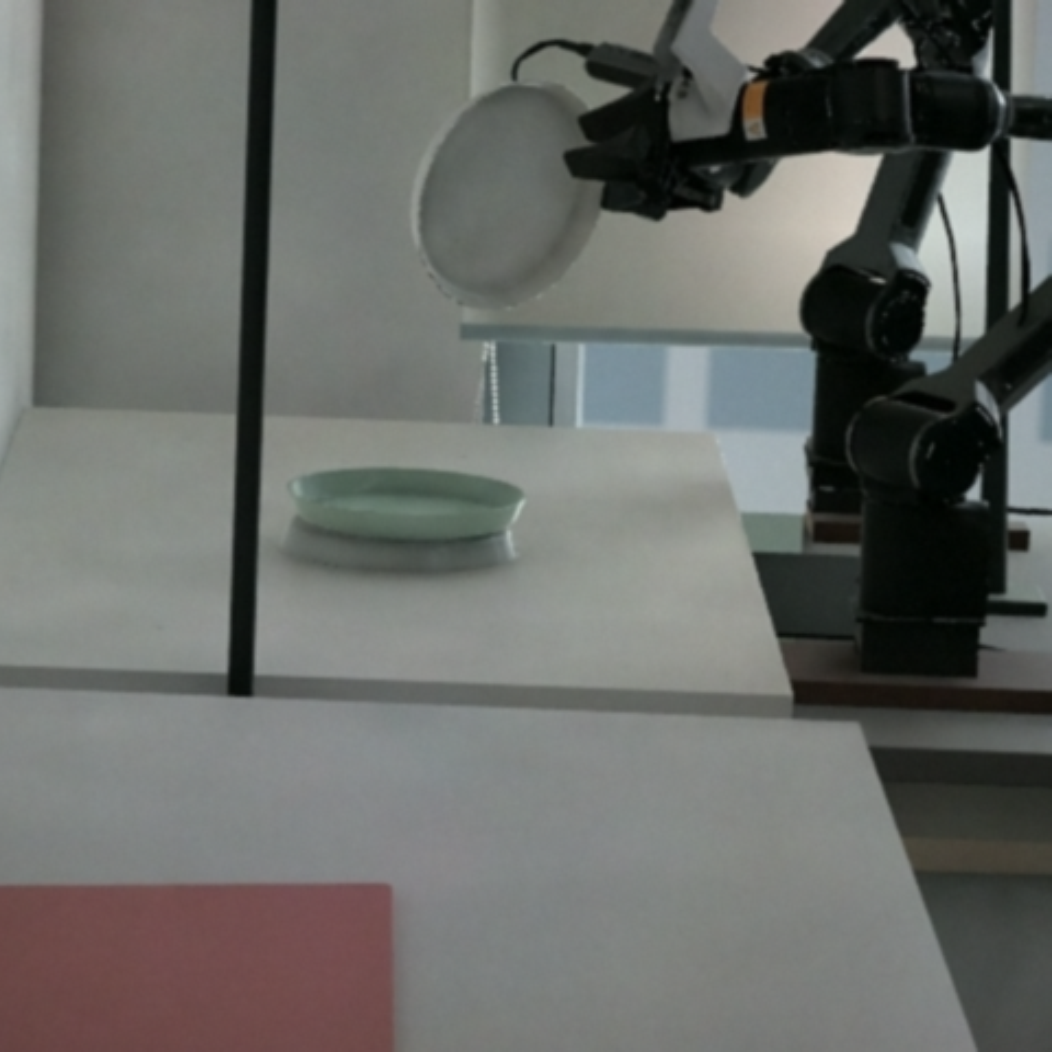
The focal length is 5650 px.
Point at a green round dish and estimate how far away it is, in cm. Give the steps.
Position in the image: (472, 513)
Endpoints: (291, 496), (518, 509)
Apparent size = √((518 − 291)² + (509 − 496)²) = 227 px
Actual size ≈ 17.4 cm
Depth = focal length × actual size / apparent size = 5650 × 17.4 / 227 = 433.1 cm
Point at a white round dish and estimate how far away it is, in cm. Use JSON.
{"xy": [470, 207], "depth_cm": 431.9}
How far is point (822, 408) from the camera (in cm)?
468.5
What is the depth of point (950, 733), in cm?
400.7
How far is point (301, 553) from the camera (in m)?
4.316
